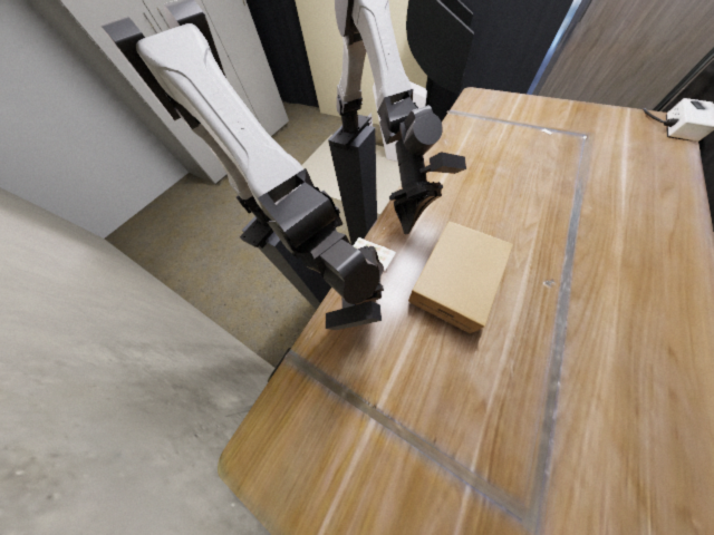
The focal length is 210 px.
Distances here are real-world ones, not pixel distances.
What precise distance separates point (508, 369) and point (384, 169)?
1.966 metres

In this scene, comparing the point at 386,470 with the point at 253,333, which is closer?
the point at 386,470

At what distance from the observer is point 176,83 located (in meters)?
0.212

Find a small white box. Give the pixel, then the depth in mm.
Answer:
[678, 126], 625 mm

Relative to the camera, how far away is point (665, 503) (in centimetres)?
30.7

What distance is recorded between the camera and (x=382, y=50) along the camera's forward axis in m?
0.410

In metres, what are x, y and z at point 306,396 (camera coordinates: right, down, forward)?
(-0.102, 0.259, 0.419)

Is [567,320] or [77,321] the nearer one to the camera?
[567,320]

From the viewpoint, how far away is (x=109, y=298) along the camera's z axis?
0.804 m

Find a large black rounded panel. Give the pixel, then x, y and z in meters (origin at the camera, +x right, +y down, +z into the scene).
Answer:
(432,42), at (0.495, -1.478, 1.371)

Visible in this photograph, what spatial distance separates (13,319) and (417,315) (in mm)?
849

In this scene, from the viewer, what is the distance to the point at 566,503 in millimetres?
317

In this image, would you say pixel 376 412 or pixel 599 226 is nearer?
pixel 376 412

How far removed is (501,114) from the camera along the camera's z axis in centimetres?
79.6

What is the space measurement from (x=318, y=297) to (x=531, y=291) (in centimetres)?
80.2

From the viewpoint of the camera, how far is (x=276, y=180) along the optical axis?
23.3 centimetres

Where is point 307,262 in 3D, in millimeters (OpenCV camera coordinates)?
(-72, -7, 302)

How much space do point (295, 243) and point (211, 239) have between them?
6.512ft

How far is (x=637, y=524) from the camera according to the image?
0.985 feet

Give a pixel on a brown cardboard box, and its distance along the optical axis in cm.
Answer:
(474, 275), 42.7 cm
